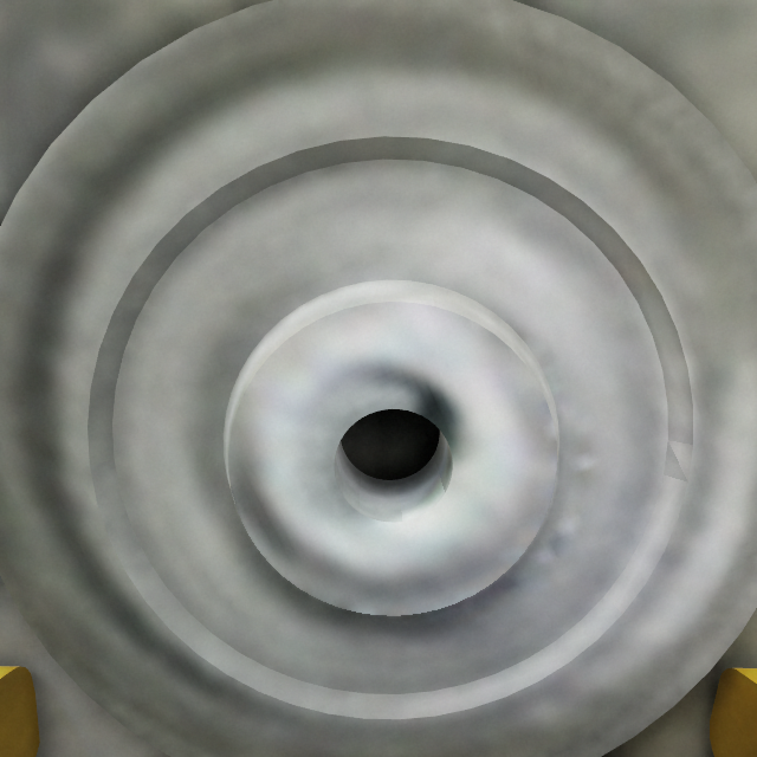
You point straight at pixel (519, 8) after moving 0.02 metres right and 0.08 metres up.
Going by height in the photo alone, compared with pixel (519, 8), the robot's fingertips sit lower.
